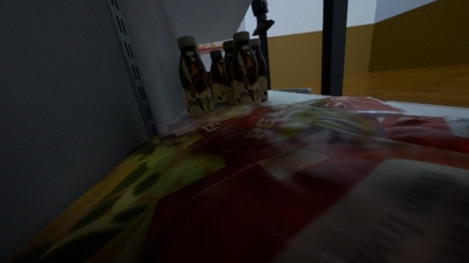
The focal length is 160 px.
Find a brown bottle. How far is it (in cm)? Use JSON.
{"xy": [250, 66], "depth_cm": 32.3}
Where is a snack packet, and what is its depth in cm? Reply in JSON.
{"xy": [195, 124], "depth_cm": 16.3}
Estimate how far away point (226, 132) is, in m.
0.136
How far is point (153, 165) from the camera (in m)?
0.113
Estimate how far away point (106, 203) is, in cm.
8.0
